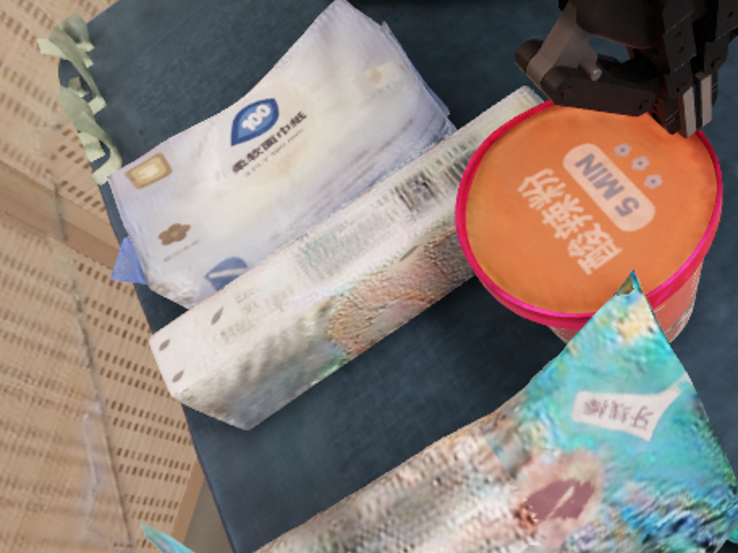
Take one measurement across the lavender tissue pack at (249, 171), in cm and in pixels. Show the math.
True size: about 21.4 cm
Edges: (111, 272), (407, 56)
Size in the image = sqrt((407 - 111)^2 + (272 - 56)^2) = 366 px
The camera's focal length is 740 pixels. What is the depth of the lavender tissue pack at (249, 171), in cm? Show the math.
Distance from the camera = focal length * true size / size in the image = 740 * 21.4 / 366 = 43.3 cm
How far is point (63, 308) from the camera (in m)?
1.011
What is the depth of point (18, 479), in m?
0.947
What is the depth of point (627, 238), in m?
0.324
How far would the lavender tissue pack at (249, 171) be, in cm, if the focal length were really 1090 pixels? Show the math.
Distance from the camera = focal length * true size / size in the image = 1090 * 21.4 / 366 = 63.7 cm
